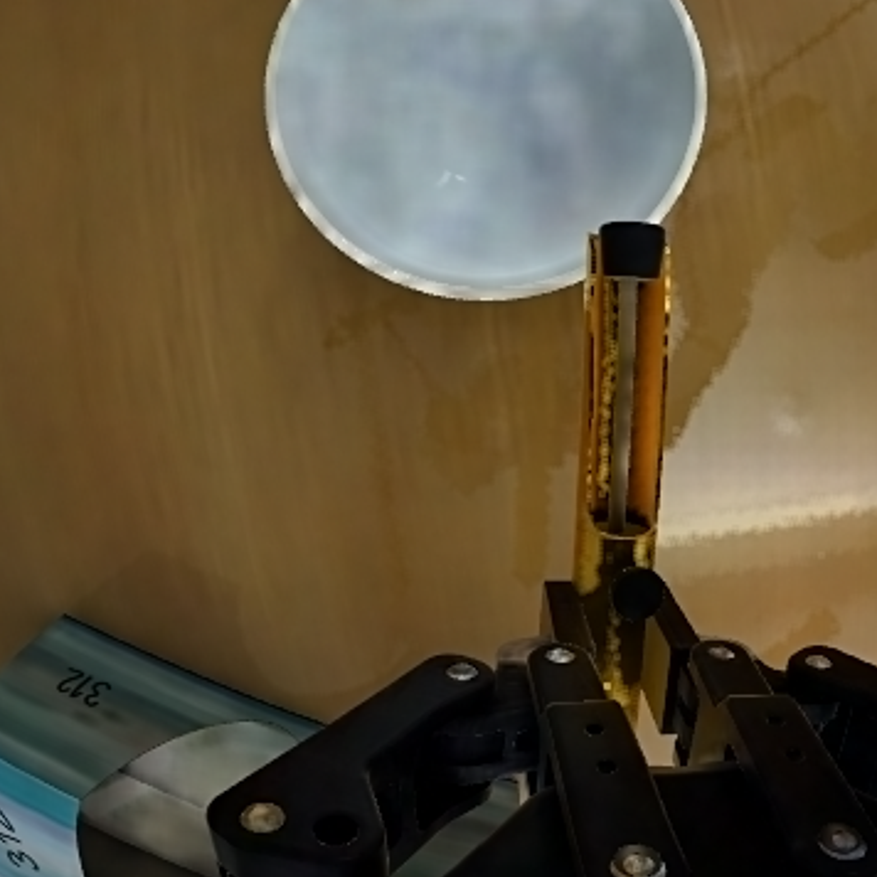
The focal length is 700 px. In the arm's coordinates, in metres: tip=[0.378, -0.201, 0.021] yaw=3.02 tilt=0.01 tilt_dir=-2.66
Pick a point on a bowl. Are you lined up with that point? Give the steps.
Bowl: pixel (491, 163)
Going straight down, the gripper lands at: (557, 502)
Offset right in the picture ~ -0.031 m
Offset up in the picture ~ 0.127 m
Picture right, in the arm's axes = (cos(yaw), sin(yaw)) = (cos(3.02), sin(3.02)) = (-0.993, 0.121)
Picture up, in the arm's axes = (-sin(yaw), cos(yaw)) = (-0.121, -0.993)
Move = offset right * picture right + offset up * picture up = -0.031 * (-0.993, 0.121) + 0.127 * (-0.121, -0.993) = (0.015, -0.130) m
Goal = tip + move = (0.378, -0.201) + (0.015, -0.130) = (0.393, -0.331) m
Length of the move = sqrt(0.015**2 + (-0.130)**2) = 0.131 m
Lined up (within 0.02 m)? 0.131 >= 0.02, so no
